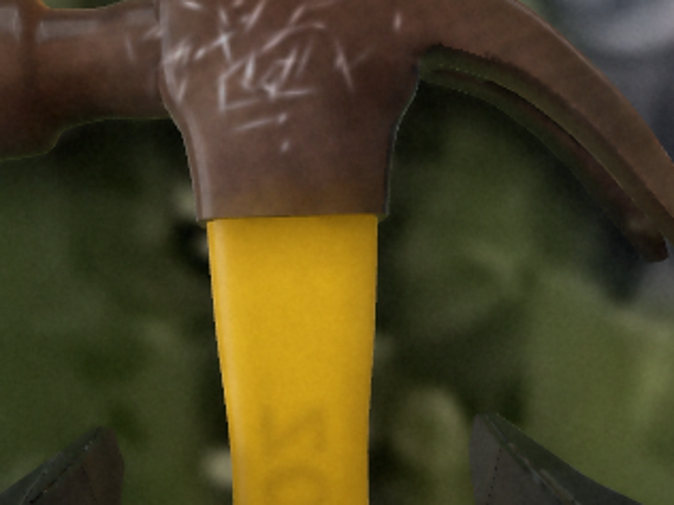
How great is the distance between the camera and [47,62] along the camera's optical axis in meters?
0.15

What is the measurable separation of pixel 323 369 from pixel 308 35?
2.11 inches

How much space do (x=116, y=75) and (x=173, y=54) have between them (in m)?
0.01

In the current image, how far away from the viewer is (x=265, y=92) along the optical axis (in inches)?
5.71

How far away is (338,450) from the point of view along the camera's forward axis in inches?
5.84

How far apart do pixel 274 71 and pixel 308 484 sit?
0.217 feet

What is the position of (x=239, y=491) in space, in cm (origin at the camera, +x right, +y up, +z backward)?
(-1.6, -3.8, -14.8)

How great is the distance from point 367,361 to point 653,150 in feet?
0.19

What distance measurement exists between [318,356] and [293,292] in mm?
11

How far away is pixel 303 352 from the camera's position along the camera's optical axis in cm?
14.8

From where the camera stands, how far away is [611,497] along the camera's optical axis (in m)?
0.10

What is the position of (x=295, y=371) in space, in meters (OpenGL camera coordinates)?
(-0.007, -0.019, -0.148)

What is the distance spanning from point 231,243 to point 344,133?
0.03 m

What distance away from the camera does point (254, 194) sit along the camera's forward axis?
0.14 m

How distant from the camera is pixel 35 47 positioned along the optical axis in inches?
5.71

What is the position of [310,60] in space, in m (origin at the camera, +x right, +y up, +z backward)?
(-0.004, 0.030, -0.146)

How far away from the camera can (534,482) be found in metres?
0.11

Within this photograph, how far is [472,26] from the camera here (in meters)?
0.15
